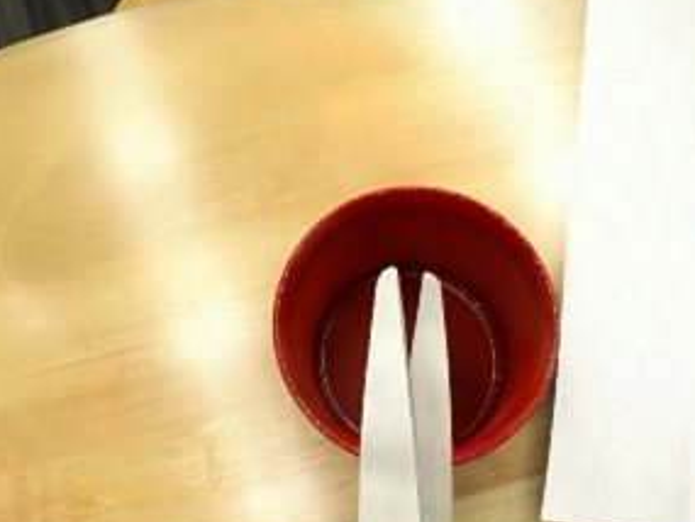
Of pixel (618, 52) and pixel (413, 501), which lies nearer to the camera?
Pixel (413, 501).
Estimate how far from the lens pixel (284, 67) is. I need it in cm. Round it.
34 cm.
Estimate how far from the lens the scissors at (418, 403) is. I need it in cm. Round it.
15 cm.
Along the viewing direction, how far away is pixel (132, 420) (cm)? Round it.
30 cm.
